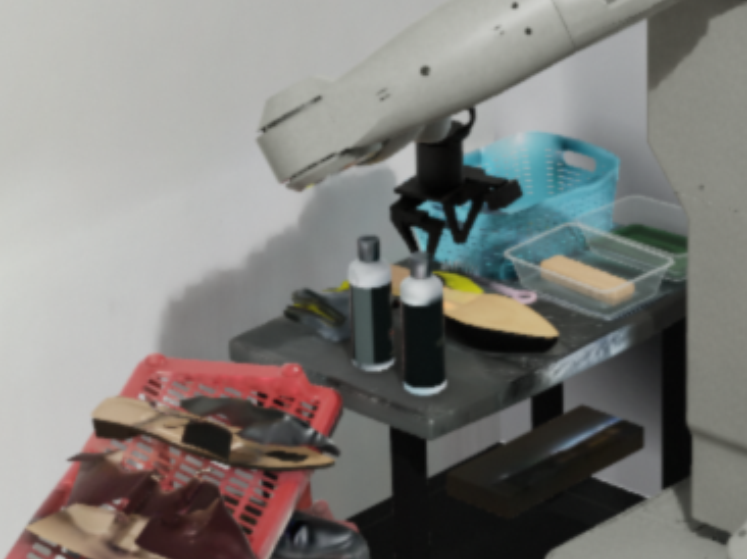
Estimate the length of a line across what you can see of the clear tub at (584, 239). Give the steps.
Physical size ≈ 18.9 cm
Edges: (519, 244), (654, 294)
Size in pixels = √((654 - 519)² + (294 - 244)²) = 144 px
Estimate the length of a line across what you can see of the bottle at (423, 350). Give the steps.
Physical size ≈ 14.3 cm
Edges: (421, 279), (425, 395)
Size in pixels = √((425 - 421)² + (395 - 279)²) = 116 px
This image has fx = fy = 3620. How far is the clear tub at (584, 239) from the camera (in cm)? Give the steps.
Depth = focal length · physical size / size in pixels = 3620 · 18.9 / 144 = 475.1 cm
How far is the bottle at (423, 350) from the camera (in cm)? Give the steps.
Depth = focal length · physical size / size in pixels = 3620 · 14.3 / 116 = 446.3 cm
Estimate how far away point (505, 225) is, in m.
4.53
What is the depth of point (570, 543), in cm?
432.0
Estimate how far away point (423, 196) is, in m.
4.29
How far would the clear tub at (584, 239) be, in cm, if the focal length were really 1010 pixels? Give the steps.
Depth = focal length · physical size / size in pixels = 1010 · 18.9 / 144 = 132.6 cm
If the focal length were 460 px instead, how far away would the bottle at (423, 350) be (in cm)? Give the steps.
Depth = focal length · physical size / size in pixels = 460 · 14.3 / 116 = 56.7 cm
